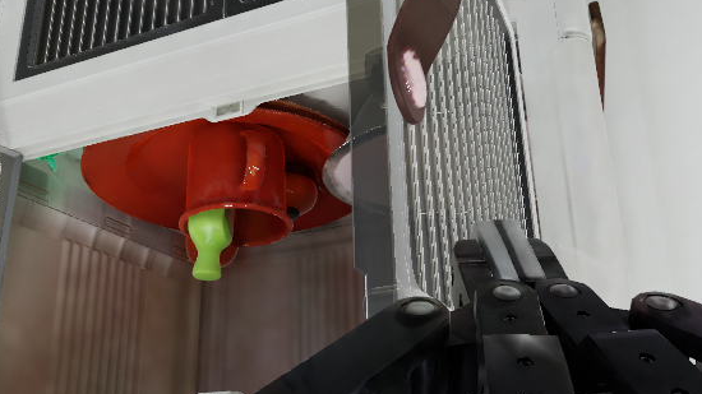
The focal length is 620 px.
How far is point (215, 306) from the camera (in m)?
0.72
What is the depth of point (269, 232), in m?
0.54
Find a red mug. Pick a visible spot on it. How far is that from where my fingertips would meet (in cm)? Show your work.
Where the fingertips would meet: at (488, 256), depth ≈ 17.0 cm
Red mug: at (218, 172), depth ≈ 48.1 cm
Ahead = object depth - fingertip depth = 48.1 - 17.0 = 31.1 cm
Right of the fingertips ≈ -15.5 cm
Down from the fingertips ≈ -6.5 cm
Distance = √(ahead² + right² + down²) = √(31.1² + (-15.5)² + (-6.5)²) = 35.4 cm
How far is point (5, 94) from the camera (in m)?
0.49
